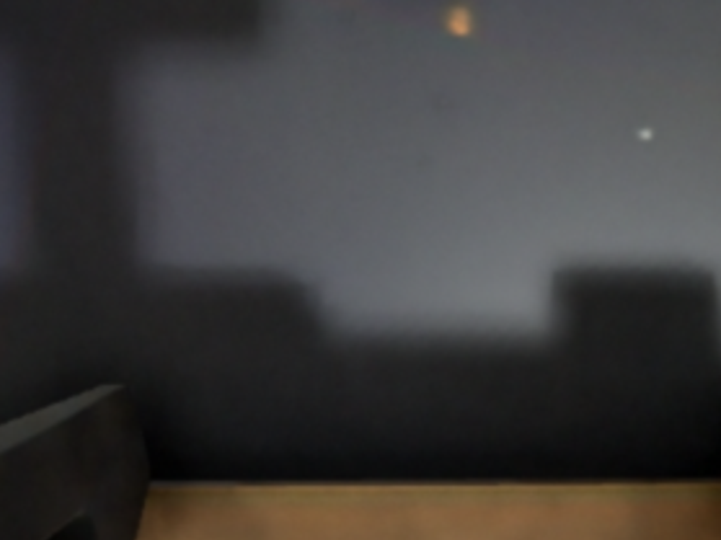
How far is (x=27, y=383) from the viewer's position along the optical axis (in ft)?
0.30

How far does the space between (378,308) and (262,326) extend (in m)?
0.01

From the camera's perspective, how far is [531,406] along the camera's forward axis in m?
0.09

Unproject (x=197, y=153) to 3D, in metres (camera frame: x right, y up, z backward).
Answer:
(-0.020, 0.014, -0.092)

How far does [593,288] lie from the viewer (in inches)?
3.45

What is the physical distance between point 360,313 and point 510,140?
28mm

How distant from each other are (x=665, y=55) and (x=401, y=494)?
0.06 meters

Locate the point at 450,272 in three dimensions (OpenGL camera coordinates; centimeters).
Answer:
(1.1, 0.0, -8.9)

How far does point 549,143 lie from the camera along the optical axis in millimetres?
88

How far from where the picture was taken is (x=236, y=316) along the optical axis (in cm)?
9.1

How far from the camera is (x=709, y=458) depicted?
0.09m

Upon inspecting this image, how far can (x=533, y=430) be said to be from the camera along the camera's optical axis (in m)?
0.09

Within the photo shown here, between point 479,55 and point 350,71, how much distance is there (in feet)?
0.05

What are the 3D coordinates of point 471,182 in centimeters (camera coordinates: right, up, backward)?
(1.4, 1.1, -8.9)

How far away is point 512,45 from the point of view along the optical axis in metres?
0.09

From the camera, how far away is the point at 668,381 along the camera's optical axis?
0.09m

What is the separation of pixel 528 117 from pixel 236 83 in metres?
0.04

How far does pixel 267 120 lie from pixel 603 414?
0.06m
